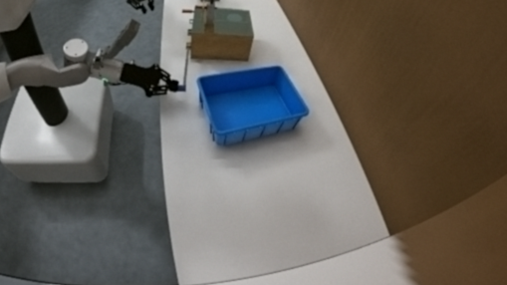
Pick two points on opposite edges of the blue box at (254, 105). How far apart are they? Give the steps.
True size ≈ 18.1 cm
Opposite edges: (246, 68), (261, 136)
Size in pixels = √((261 − 246)² + (136 − 68)²) = 70 px
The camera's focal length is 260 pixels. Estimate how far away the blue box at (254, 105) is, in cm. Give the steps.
Depth = focal length × true size ÷ size in pixels = 260 × 18.1 ÷ 70 = 67.2 cm
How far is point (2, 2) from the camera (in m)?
0.38
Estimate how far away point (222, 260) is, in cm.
44.2
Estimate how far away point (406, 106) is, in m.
0.49
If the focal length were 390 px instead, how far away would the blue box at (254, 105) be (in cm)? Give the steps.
Depth = focal length × true size ÷ size in pixels = 390 × 18.1 ÷ 70 = 100.8 cm
